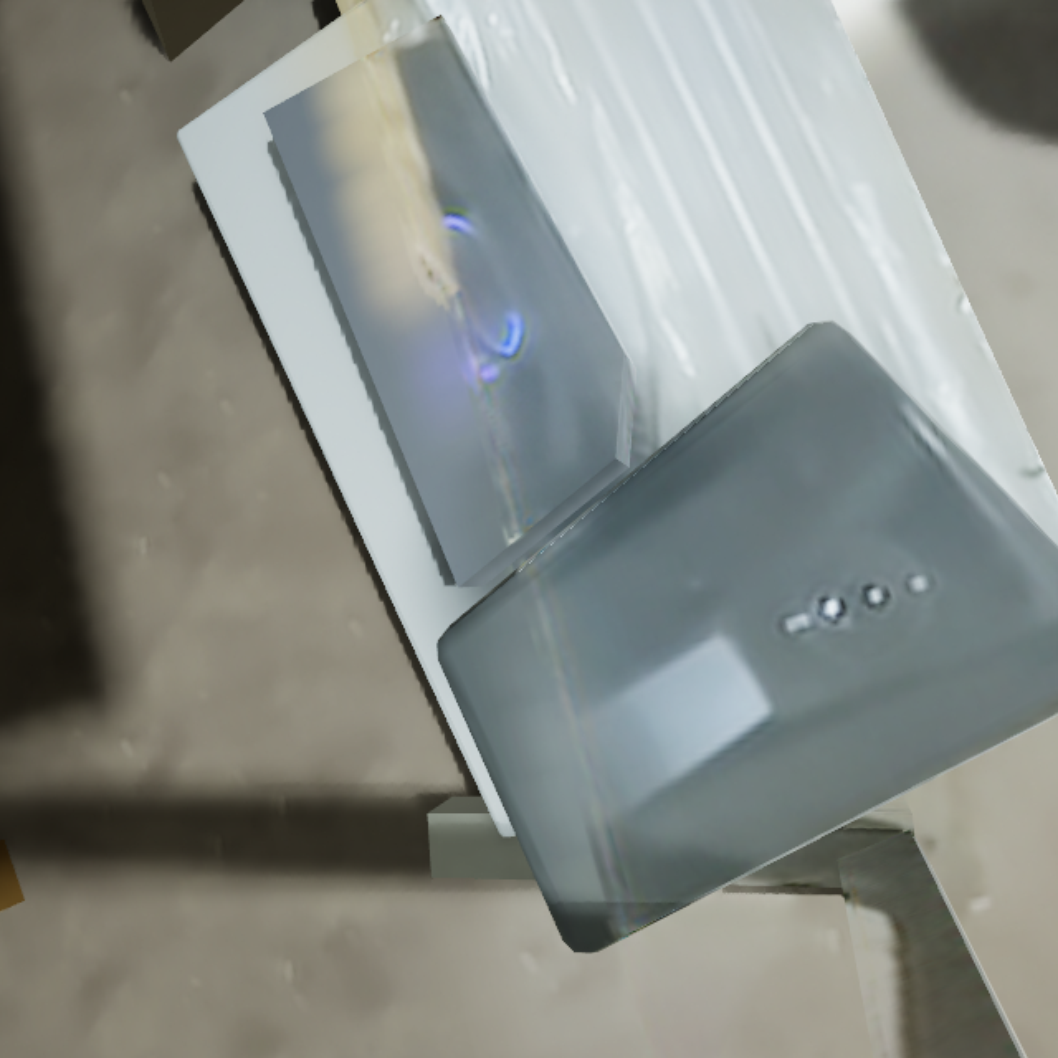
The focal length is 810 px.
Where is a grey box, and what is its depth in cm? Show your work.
Pixel: (840, 658)
Edges: (479, 753), (999, 485)
Size in the image = √((999 − 479)² + (753 − 485)²) = 585 px
Actual size ≈ 18.9 cm
Distance = focal length × actual size / size in the image = 810 × 18.9 / 585 = 26.2 cm
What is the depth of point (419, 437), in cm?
34.4
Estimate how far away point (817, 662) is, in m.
0.255
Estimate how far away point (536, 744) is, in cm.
27.8
